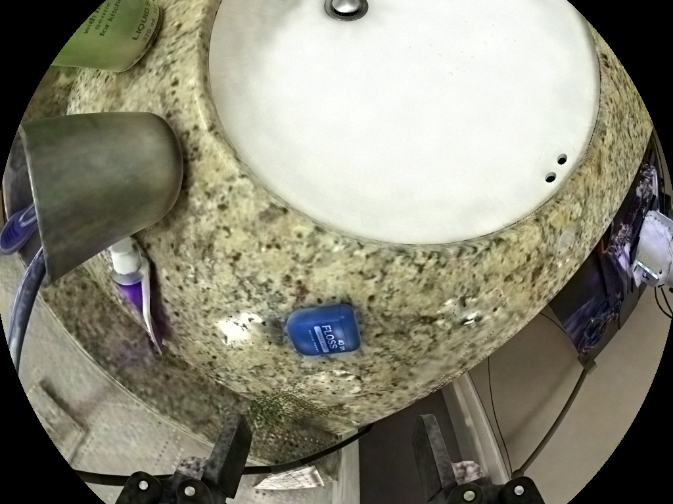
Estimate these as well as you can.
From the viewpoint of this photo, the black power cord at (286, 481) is 15.4 centimetres away.
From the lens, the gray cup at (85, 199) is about 5.5 centimetres away.
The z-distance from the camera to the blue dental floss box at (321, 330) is 16.3 centimetres.
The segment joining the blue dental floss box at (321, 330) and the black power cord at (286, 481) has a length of 18.1 centimetres.
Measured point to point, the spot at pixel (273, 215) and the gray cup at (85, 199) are 11.2 centimetres apart.
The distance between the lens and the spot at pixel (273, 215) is 14.7 centimetres.
